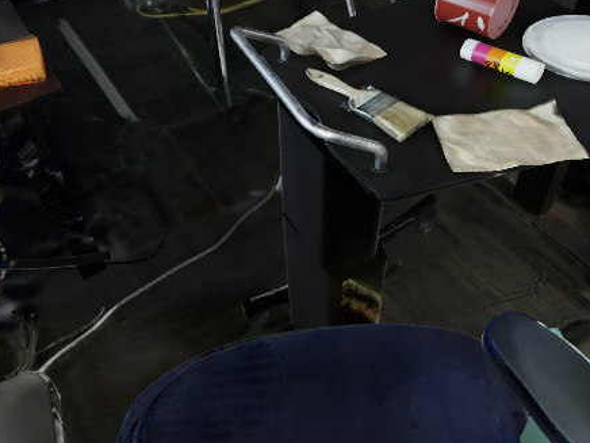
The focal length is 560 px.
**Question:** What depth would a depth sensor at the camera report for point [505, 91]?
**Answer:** 800 millimetres

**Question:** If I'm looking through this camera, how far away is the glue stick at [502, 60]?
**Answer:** 812 millimetres

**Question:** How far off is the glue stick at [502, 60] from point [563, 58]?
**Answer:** 98 millimetres

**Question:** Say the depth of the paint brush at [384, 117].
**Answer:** 743 millimetres

